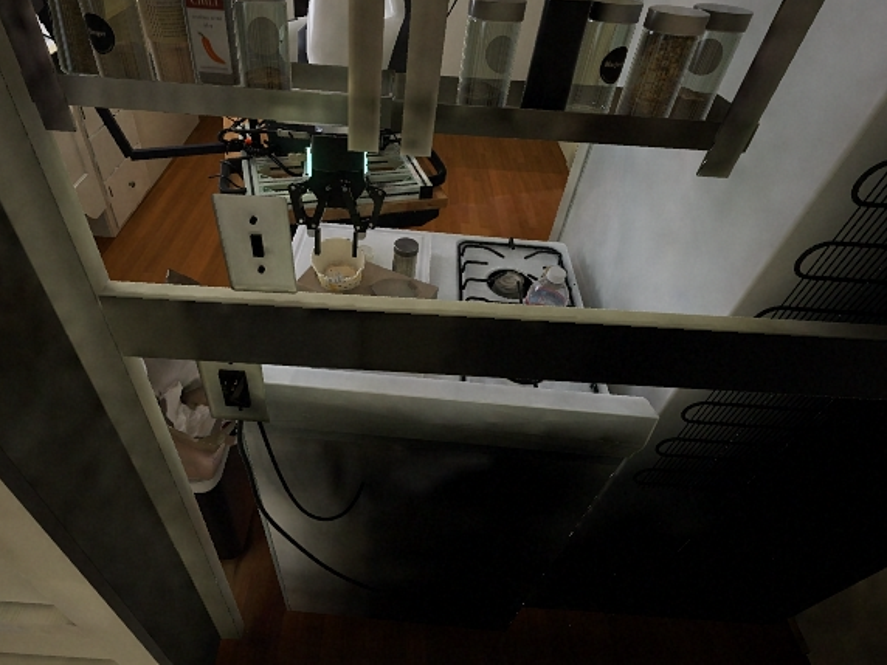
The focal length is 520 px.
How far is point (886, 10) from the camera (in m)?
0.468
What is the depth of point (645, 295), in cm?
87.2
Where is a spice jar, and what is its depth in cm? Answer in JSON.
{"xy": [669, 51], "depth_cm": 40.0}
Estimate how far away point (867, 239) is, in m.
0.567
